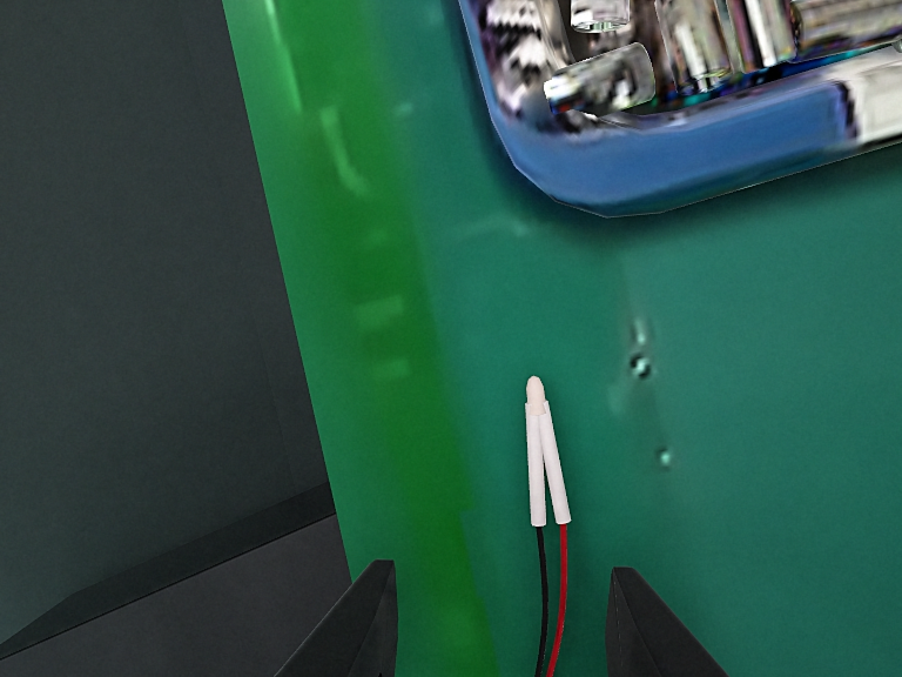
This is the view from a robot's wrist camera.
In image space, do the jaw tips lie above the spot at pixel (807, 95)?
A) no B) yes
A) no

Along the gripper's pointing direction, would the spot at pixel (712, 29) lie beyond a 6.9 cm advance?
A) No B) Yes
A) No

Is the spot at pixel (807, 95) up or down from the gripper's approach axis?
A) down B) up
B) up

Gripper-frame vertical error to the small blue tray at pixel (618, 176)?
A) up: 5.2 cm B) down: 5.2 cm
A) up: 5.2 cm

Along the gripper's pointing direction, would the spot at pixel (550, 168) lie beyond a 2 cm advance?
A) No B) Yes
B) Yes

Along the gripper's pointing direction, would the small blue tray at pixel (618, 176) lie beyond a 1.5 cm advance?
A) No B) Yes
B) Yes

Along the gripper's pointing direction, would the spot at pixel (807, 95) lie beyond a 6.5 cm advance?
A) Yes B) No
B) No

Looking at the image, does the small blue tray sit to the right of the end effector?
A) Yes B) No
A) Yes

